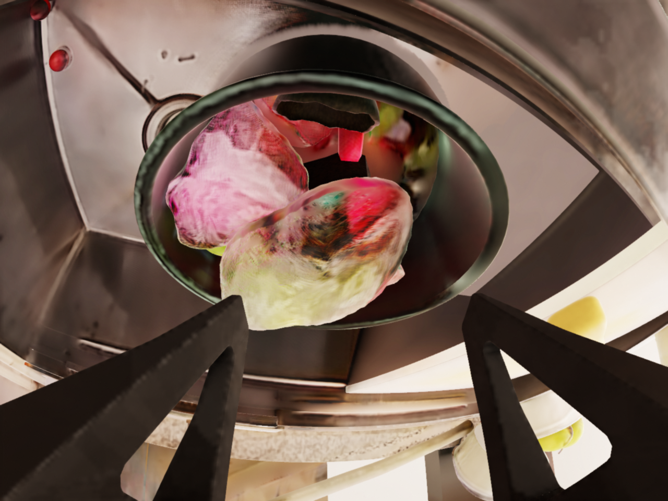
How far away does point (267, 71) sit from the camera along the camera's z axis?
4.60 inches

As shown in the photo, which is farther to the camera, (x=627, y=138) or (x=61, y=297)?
(x=61, y=297)

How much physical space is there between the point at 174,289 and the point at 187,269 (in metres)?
0.17

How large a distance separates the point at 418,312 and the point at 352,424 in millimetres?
189

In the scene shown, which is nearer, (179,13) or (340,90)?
(340,90)

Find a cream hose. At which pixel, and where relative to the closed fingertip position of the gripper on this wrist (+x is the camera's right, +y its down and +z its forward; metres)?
(364, 473), offset (0.037, 0.309, 0.261)

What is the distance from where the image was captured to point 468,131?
10.3 cm

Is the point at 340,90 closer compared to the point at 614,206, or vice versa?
the point at 340,90

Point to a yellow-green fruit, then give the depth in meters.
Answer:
(556, 444), 0.280 meters

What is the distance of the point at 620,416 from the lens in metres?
0.02

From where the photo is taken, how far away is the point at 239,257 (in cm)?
15.8

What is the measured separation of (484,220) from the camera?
0.17 metres

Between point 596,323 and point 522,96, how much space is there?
0.09 m

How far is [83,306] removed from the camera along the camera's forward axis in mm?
281

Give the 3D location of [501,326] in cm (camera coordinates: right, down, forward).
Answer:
(4.1, 1.8, 6.2)

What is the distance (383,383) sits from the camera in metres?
0.27

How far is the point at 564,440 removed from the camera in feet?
0.90

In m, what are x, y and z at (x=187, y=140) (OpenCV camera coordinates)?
(-0.099, -0.074, 0.173)

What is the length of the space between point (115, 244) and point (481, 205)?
0.45 metres
